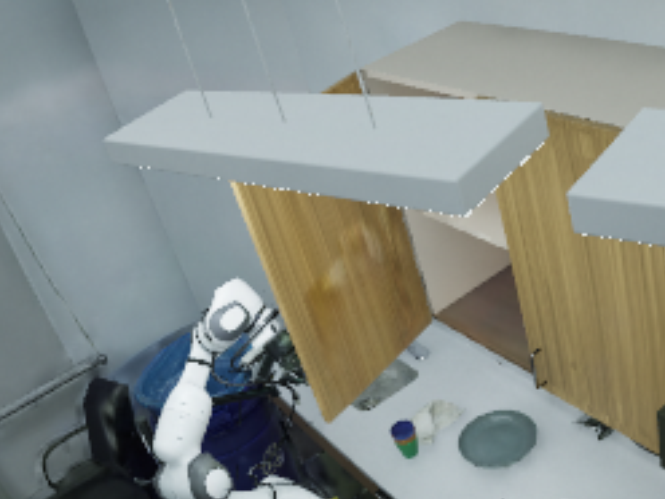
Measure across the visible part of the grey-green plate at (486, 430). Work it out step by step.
True span ~ 24.4 cm
Edges: (458, 439), (536, 439)
Span in the image = 536 - 458 = 78 px
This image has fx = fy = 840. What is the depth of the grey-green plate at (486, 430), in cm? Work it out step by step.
Distance = focal length * true span / span in the image = 840 * 24.4 / 78 = 262.8 cm
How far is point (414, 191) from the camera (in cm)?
95.7
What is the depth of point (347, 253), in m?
2.048
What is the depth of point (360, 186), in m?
1.017
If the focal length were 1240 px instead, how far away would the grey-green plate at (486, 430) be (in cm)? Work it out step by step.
Distance = focal length * true span / span in the image = 1240 * 24.4 / 78 = 387.9 cm
